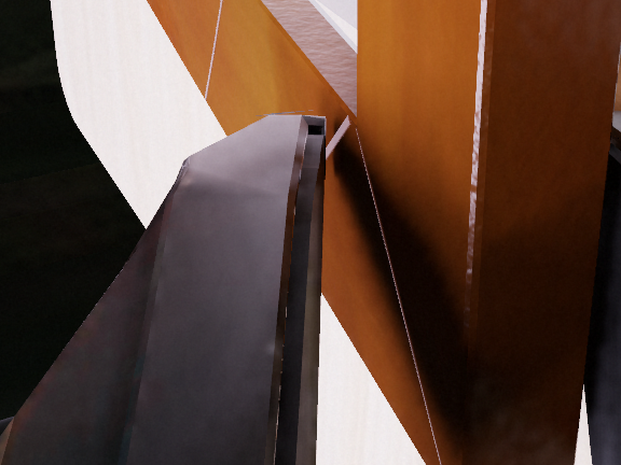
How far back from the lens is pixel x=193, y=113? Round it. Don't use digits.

Sixteen inches

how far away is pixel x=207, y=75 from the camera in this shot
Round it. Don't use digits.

Six inches

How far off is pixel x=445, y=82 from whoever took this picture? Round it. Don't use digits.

Three inches

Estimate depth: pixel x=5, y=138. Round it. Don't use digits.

Sixty-five inches

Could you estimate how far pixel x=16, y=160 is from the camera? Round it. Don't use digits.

Sixty-six inches

